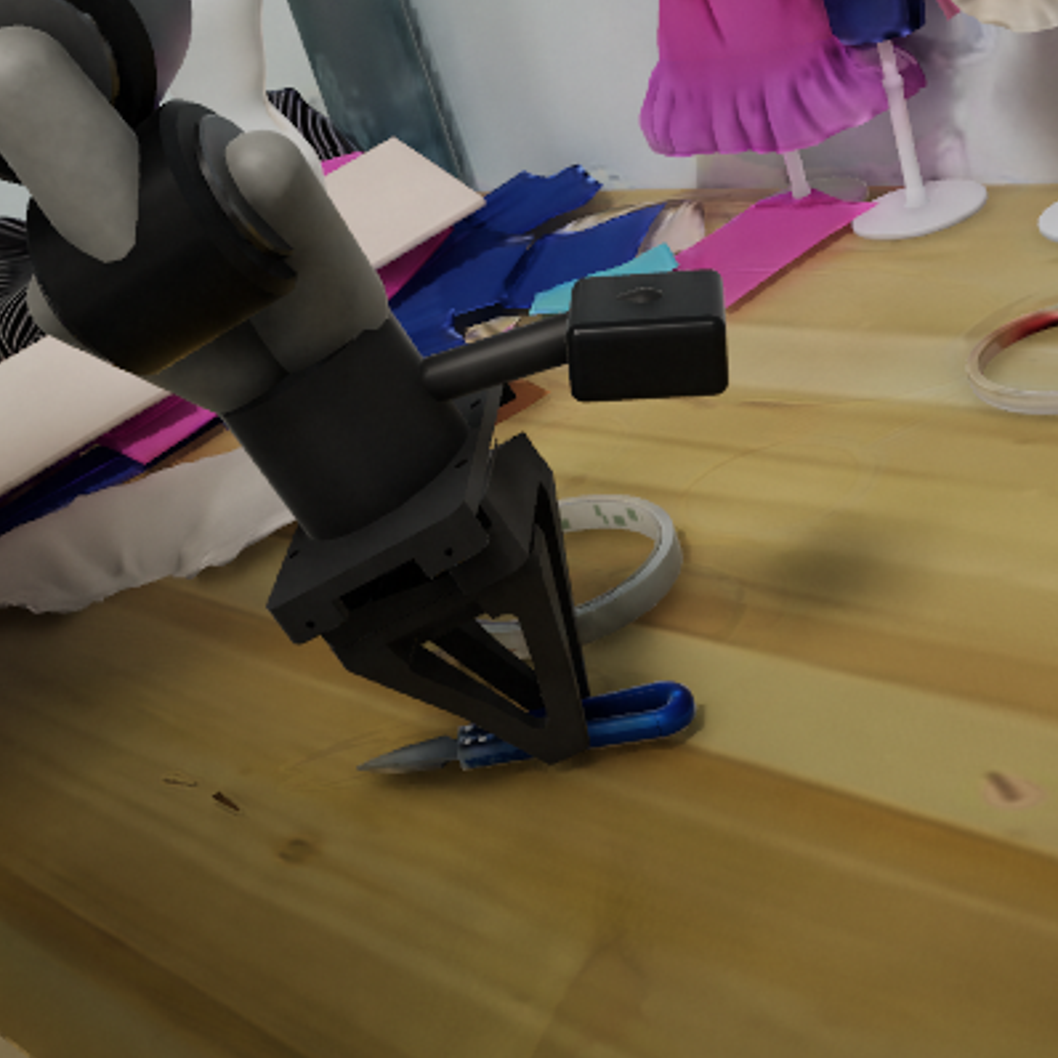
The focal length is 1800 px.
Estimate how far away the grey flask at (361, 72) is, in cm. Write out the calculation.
Physical size: about 6.5 cm
Opposite edges: (319, 87), (419, 53)
Size in the image = sqrt((419 - 319)^2 + (87 - 53)^2) = 106 px
Depth = focal length * physical size / size in the image = 1800 * 6.5 / 106 = 110.4 cm
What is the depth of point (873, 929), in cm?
43.9
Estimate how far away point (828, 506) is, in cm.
63.4
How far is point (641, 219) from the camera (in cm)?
95.8
